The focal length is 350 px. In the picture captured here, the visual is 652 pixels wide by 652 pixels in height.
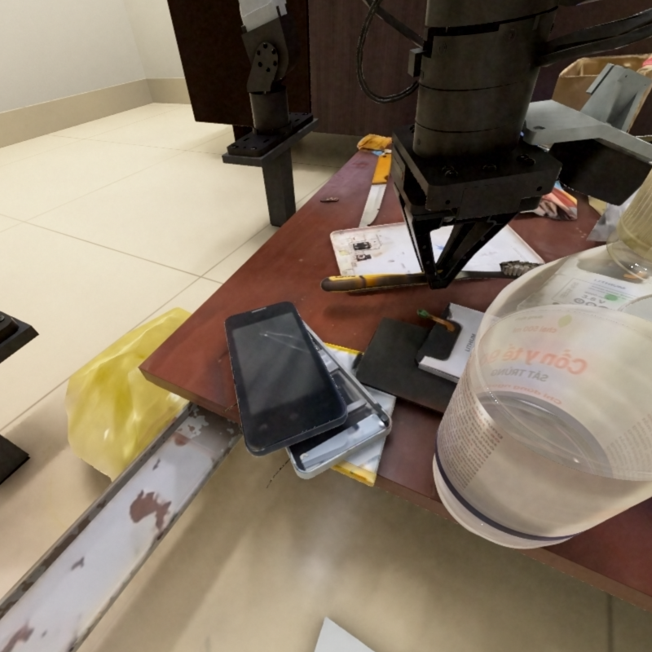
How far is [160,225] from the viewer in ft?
2.53

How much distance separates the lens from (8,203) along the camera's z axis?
0.91m

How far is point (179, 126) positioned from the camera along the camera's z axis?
1485mm

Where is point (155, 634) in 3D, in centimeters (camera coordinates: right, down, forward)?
(-13.1, 23.7, 23.4)

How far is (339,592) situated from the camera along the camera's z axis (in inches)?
10.29

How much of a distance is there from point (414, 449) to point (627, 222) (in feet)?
0.53

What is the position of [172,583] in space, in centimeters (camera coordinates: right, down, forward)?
(-12.8, 21.5, 25.9)

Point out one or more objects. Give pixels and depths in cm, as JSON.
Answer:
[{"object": "black phone", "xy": [270, 367], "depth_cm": 22.6}]

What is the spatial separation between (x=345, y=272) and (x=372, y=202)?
14.1cm

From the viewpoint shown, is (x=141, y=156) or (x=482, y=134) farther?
(x=141, y=156)

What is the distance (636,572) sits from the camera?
169mm

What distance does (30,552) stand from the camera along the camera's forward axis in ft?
0.89

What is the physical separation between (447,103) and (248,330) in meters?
0.18

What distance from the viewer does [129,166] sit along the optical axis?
3.623ft

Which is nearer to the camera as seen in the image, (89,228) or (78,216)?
(89,228)

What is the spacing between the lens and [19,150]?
4.362 ft

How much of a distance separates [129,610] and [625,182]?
44.6 centimetres

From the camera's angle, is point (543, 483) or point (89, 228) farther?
point (89, 228)
